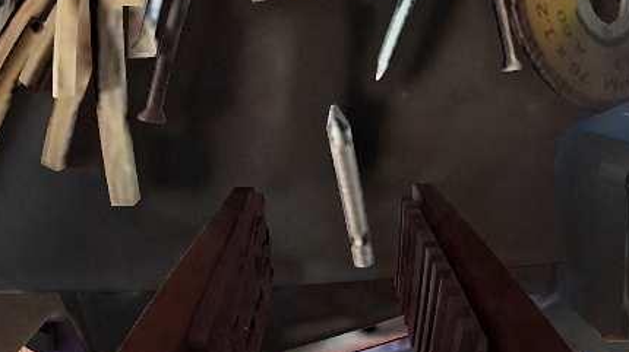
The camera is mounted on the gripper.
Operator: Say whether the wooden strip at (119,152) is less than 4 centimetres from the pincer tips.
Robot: No.
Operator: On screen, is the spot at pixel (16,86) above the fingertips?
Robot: Yes.
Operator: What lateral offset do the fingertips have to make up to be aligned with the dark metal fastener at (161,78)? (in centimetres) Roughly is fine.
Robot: Left by 5 centimetres.
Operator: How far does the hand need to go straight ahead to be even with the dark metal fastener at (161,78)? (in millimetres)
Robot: Roughly 38 millimetres.
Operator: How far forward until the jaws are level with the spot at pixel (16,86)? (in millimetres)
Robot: Roughly 40 millimetres.
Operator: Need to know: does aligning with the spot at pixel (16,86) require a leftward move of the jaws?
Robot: Yes.
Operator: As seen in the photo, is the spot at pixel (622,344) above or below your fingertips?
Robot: Below.
